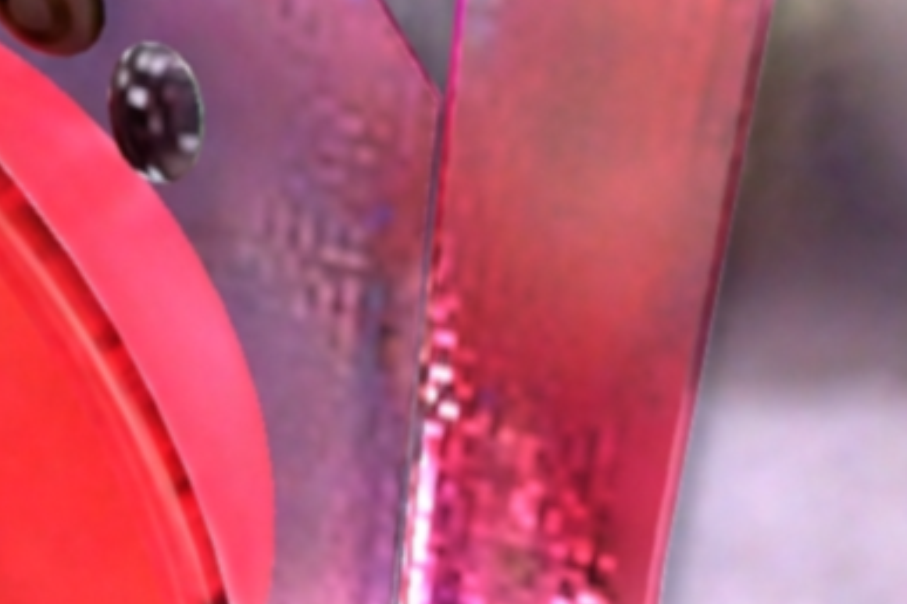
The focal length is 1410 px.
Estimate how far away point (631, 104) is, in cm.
14.0
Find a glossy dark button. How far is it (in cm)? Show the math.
Position in the image: (151, 80)
Edge pixels: (155, 42), (155, 182)
Apparent size = 182 − 42 = 140 px
Physical size ≈ 1.5 cm
Depth = focal length × physical size / apparent size = 1410 × 1.5 / 140 = 15.1 cm
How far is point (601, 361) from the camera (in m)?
0.152
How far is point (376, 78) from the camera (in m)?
0.150
